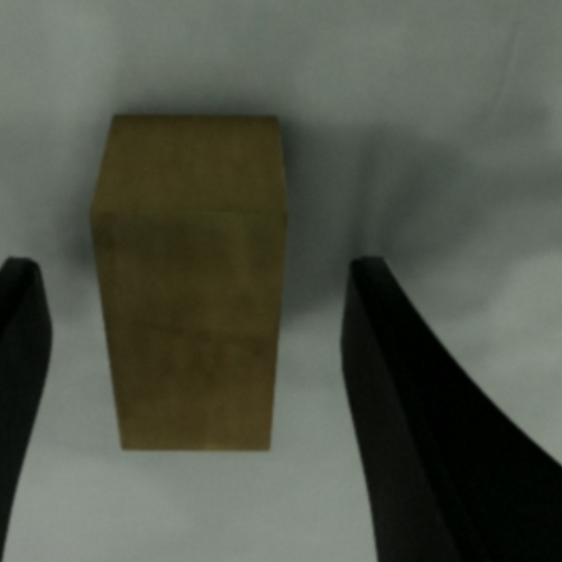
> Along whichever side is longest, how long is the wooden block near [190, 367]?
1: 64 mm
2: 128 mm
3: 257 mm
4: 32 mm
1
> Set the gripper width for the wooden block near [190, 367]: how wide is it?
29 mm
